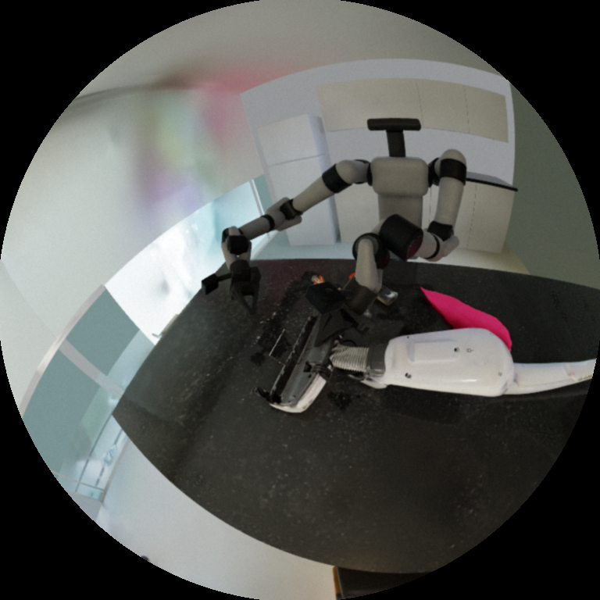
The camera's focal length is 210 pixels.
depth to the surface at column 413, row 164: 491 millimeters
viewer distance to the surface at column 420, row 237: 286 millimeters
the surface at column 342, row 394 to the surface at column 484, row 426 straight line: 317 millimeters
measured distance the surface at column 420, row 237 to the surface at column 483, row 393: 276 millimeters
